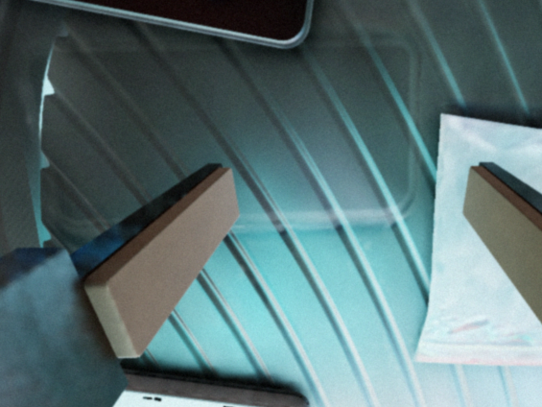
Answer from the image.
### Say whether the surface at column 213, row 396 sits closer to the lens than the surface at column 501, row 235 does.
no

### Taking depth into account, what's the distance between the surface at column 225, row 222 and the surface at column 252, row 399? A rough figure will do. Write numbers in words.
ten centimetres

### Tell me the distance between the camera and the surface at column 252, row 399. A rough figure will do. Write numbers in words.
fourteen centimetres

### depth of the surface at column 441, row 172
A rough figure will do. Write numbers in words.
ten centimetres

